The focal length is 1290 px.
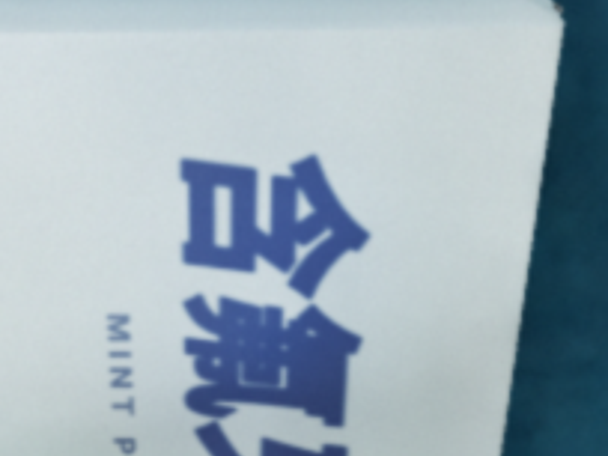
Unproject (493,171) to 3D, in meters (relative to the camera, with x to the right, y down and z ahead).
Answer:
(0.017, -0.005, 0.122)

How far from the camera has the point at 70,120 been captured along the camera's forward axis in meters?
0.116

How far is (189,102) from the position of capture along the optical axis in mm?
116

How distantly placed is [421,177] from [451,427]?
3.0 centimetres

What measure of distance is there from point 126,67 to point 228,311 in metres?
0.028

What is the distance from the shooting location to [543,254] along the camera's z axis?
17.6cm

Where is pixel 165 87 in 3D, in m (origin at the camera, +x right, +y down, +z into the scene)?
(-0.012, -0.013, 0.115)

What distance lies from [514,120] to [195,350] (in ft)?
0.126

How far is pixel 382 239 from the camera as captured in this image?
4.92 inches

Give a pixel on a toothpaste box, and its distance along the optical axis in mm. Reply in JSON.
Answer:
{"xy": [129, 102], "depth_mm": 116}

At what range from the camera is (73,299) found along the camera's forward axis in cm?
12.6

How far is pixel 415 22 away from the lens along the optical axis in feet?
0.377

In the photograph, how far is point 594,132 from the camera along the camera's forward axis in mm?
167

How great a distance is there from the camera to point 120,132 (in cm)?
11.7

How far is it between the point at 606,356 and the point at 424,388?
5.9 cm
